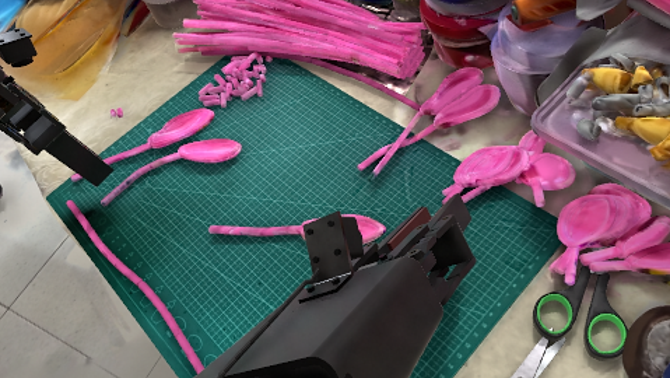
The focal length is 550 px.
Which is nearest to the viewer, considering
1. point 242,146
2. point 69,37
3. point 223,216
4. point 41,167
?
point 223,216

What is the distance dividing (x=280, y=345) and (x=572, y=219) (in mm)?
284

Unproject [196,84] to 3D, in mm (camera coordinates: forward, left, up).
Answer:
(667, 164, 125)

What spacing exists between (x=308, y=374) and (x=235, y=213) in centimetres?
33.6

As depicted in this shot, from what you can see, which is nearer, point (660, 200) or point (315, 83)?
point (660, 200)

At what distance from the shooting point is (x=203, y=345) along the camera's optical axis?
475mm

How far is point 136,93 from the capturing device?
0.69 meters

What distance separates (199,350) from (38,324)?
1190 millimetres

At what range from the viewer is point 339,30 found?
60.3 centimetres

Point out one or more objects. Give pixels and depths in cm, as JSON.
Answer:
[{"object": "pink pipe cleaner", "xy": [273, 53], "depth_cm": 65.3}]

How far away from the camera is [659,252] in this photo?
0.41 m

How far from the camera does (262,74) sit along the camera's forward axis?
63.7 centimetres

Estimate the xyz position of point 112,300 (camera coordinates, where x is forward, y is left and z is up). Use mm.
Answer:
(1445, 552, -275)

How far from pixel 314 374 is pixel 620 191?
33.6 cm

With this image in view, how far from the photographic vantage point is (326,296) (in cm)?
29.3

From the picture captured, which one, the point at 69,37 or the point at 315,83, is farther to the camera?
the point at 69,37

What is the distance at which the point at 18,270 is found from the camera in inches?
62.24

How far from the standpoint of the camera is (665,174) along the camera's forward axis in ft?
1.20
